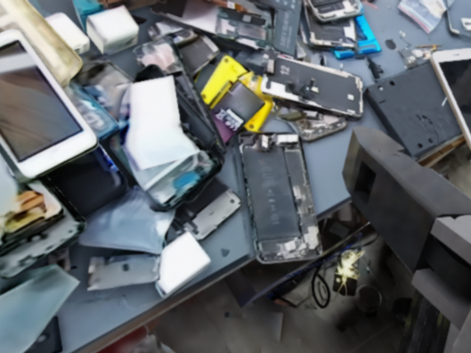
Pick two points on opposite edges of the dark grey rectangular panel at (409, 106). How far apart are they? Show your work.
True size ≈ 11.4 cm
Edges: (396, 76), (430, 152)
Apparent size = √((430 − 396)² + (152 − 76)²) = 83 px
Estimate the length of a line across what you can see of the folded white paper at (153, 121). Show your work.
True size ≈ 6.2 cm
Edges: (120, 134), (178, 113)
Apparent size = √((178 − 120)² + (134 − 113)²) = 62 px
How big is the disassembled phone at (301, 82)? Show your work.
True size ≈ 13.3 cm
Edges: (263, 73), (362, 98)
Apparent size = √((362 − 263)² + (98 − 73)²) = 102 px
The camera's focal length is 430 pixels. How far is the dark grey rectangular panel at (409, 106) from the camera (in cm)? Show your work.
Depth = focal length × true size ÷ apparent size = 430 × 11.4 ÷ 83 = 59.1 cm
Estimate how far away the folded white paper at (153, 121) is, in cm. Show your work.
Depth = focal length × true size ÷ apparent size = 430 × 6.2 ÷ 62 = 43.0 cm
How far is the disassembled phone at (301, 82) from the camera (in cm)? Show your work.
Depth = focal length × true size ÷ apparent size = 430 × 13.3 ÷ 102 = 56.1 cm
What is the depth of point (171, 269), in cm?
41.3
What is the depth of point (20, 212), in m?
0.375
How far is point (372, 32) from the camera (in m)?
0.609
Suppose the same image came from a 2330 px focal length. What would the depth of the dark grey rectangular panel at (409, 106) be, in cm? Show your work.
Depth = focal length × true size ÷ apparent size = 2330 × 11.4 ÷ 83 = 320.0 cm
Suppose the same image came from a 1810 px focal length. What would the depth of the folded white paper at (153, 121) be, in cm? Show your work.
Depth = focal length × true size ÷ apparent size = 1810 × 6.2 ÷ 62 = 181.0 cm
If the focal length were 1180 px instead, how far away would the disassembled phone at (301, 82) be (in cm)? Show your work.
Depth = focal length × true size ÷ apparent size = 1180 × 13.3 ÷ 102 = 153.9 cm
